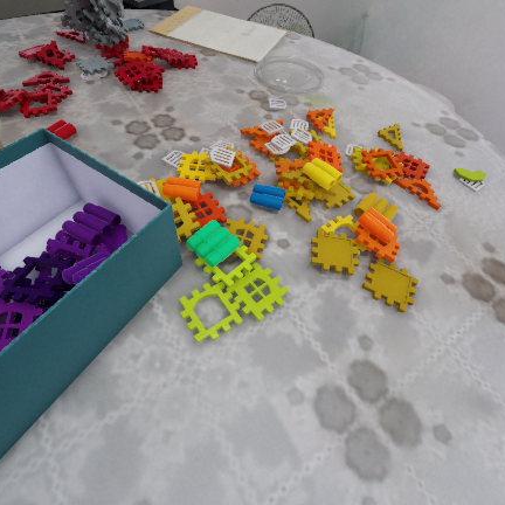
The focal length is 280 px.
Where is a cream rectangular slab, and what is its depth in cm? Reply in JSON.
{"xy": [216, 25], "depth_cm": 67.1}
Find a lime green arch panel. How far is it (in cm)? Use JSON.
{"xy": [228, 296], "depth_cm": 28.8}
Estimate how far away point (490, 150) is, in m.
0.480
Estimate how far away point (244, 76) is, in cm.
55.7
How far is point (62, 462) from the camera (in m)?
0.212
